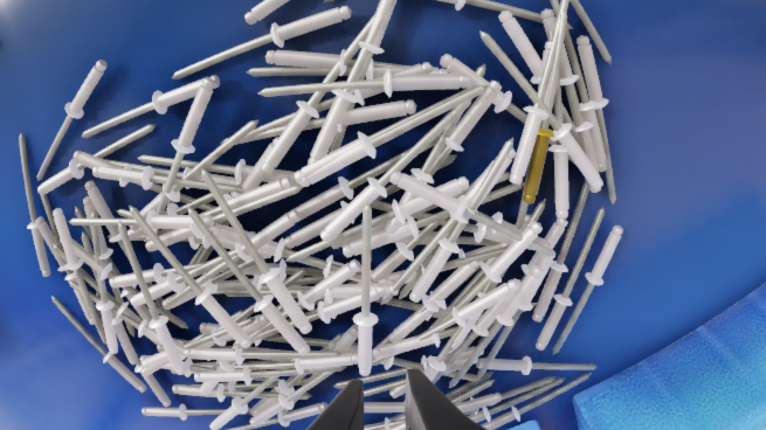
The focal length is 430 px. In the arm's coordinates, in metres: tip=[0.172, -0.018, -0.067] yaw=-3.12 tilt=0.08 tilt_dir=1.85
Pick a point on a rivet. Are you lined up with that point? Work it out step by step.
Rivet: at (345, 117)
Spot straight below the gripper: (383, 357)
Gap right in the image ≈ -0.008 m
Gap up in the image ≈ 0.063 m
Image right, in the arm's axes = (cos(yaw), sin(yaw)) = (cos(-3.12), sin(-3.12)) = (-1.000, -0.022)
Image up, in the arm's axes = (-sin(yaw), cos(yaw)) = (0.022, -1.000)
Move = gap right * image right + gap up * image up = -0.008 * (-1.000, -0.022) + 0.063 * (0.022, -1.000) = (0.009, -0.063) m
Target = tip + move = (0.172, -0.018) + (0.009, -0.063) = (0.181, -0.081) m
Distance to move = sqrt(0.009^2 + (-0.063)^2) = 0.064 m
Lined up (within 0.02 m)? 0.064 >= 0.02, so no
